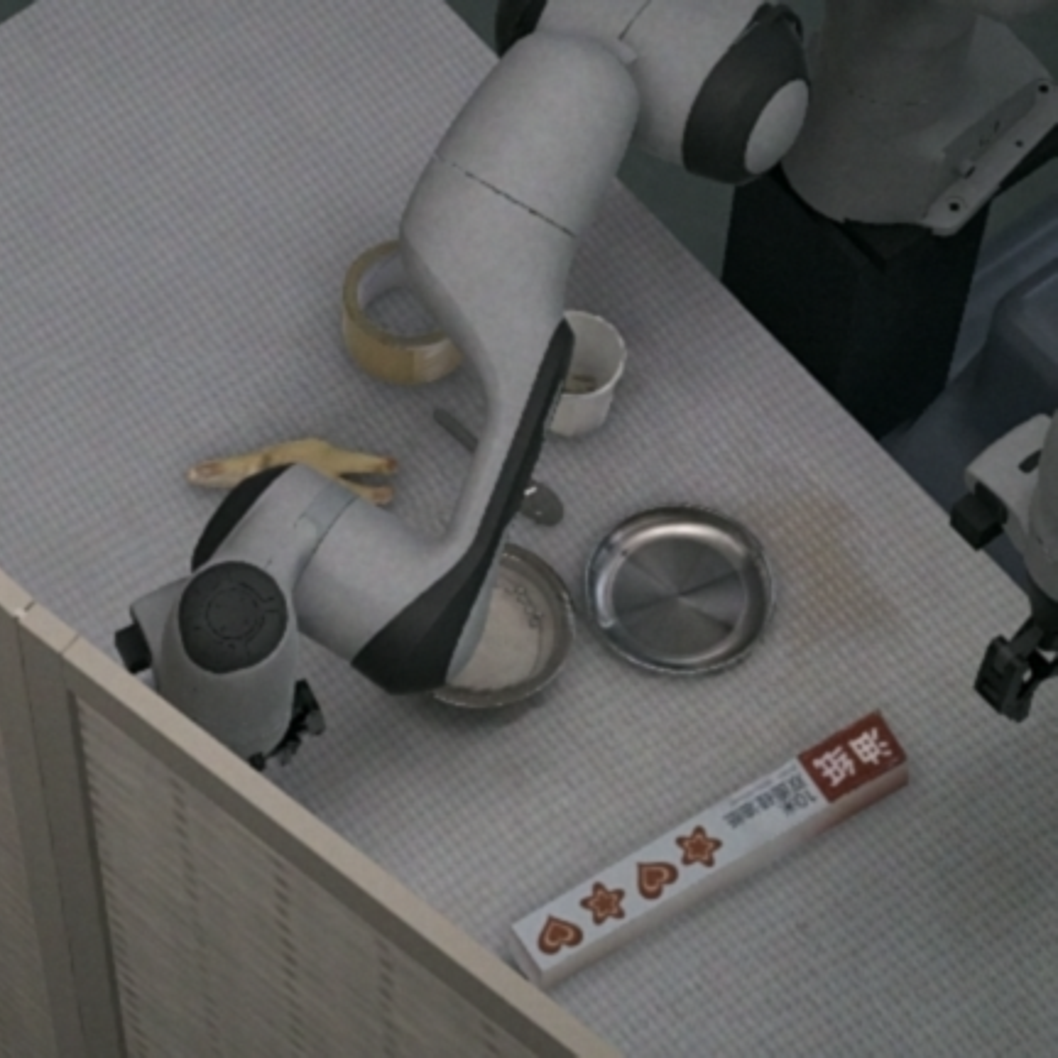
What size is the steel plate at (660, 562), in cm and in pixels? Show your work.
True size ≈ 14.0 cm
Opposite edges: (582, 587), (776, 587)
Size in pixels = 776 - 582 = 194 px
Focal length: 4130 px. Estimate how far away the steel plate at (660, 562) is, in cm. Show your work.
Distance = focal length * true size / size in pixels = 4130 * 14.0 / 194 = 298.0 cm
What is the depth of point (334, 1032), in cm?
204.7
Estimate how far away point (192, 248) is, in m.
3.184
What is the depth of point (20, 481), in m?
3.091
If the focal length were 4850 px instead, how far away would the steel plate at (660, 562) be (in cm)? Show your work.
Distance = focal length * true size / size in pixels = 4850 * 14.0 / 194 = 350.0 cm
